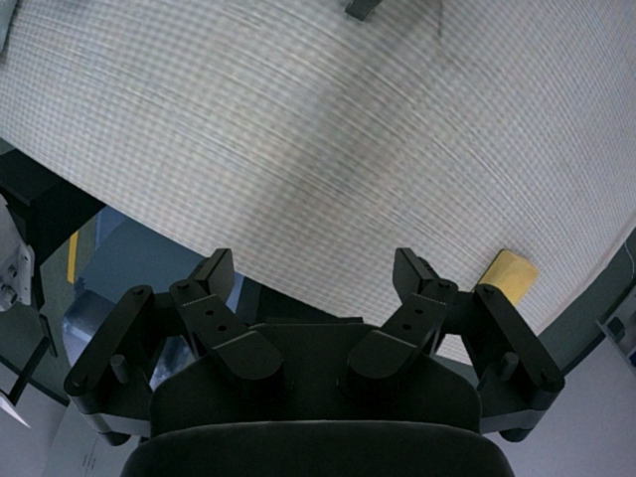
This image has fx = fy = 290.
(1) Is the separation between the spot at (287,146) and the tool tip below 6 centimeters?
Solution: no
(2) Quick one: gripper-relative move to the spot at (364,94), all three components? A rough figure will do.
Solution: 4 centimeters right / 10 centimeters up / 11 centimeters forward
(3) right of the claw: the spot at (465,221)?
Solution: yes
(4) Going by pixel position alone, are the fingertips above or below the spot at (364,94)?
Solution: below
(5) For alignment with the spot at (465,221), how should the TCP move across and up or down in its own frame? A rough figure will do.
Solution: 17 centimeters right / 2 centimeters down
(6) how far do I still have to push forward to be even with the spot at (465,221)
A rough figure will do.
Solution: approx. 13 centimeters
